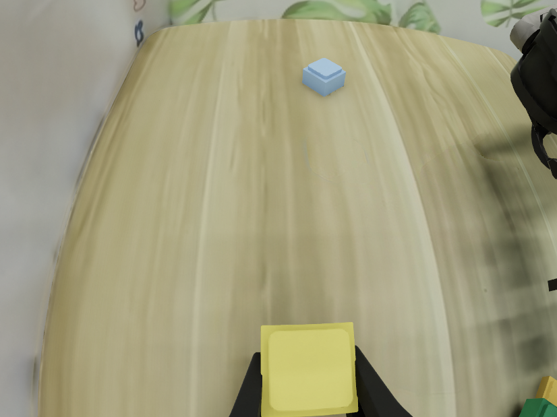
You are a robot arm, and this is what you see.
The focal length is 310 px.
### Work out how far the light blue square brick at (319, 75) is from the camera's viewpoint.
It's 11.3 inches away.

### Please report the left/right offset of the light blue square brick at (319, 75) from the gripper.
Close to 1.3 inches to the right.

